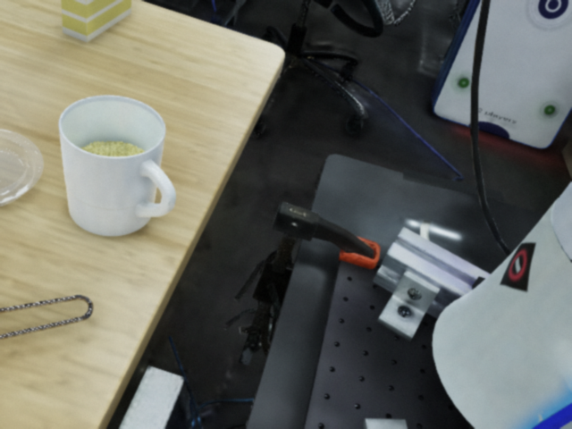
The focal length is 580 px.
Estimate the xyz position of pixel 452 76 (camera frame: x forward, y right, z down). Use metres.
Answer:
(2.059, 0.592, -0.491)

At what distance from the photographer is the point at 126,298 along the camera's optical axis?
1.334 feet

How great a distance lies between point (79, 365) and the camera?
0.364 m

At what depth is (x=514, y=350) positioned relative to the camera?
1.199 ft

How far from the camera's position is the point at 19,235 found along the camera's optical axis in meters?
0.425

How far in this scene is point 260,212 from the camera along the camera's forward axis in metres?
1.582

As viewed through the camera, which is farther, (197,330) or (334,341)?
(197,330)

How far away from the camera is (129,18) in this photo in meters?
0.681

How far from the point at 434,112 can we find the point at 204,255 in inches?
44.82

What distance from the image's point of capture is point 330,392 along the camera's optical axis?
45.8cm

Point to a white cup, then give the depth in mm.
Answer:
(114, 204), 416 mm

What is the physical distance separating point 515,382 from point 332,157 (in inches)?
15.00

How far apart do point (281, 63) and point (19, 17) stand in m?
0.294

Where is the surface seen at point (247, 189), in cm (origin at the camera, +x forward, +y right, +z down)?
(163.7, -11.0, -7.2)

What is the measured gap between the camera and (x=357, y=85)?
7.169ft

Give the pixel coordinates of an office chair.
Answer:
(294, 56)

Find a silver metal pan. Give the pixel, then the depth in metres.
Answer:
(78, 320), 0.360 metres

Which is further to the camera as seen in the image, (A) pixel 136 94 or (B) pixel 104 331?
(A) pixel 136 94

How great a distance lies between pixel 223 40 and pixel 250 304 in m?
0.783

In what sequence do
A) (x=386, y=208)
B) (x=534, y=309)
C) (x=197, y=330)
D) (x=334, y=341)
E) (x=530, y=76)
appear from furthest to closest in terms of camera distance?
1. (x=530, y=76)
2. (x=197, y=330)
3. (x=386, y=208)
4. (x=334, y=341)
5. (x=534, y=309)
